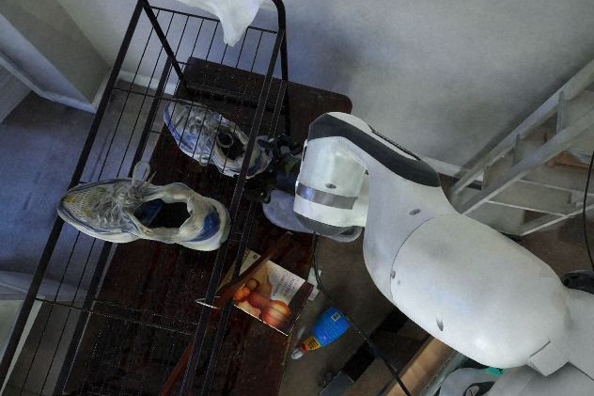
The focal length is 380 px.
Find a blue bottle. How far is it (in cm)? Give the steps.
Location: (336, 325)
Opposite edges: (305, 346), (342, 315)
Size in pixels = √((342 - 305)² + (346 - 315)²) = 48 px
Physical size ≈ 20.3 cm
Distance from the camera = focal length · physical size / size in pixels = 380 · 20.3 / 48 = 160.7 cm
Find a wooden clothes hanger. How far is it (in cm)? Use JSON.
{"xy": [218, 303], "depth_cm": 72.0}
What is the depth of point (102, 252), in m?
0.807
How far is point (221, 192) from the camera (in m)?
0.996
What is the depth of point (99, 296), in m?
0.930
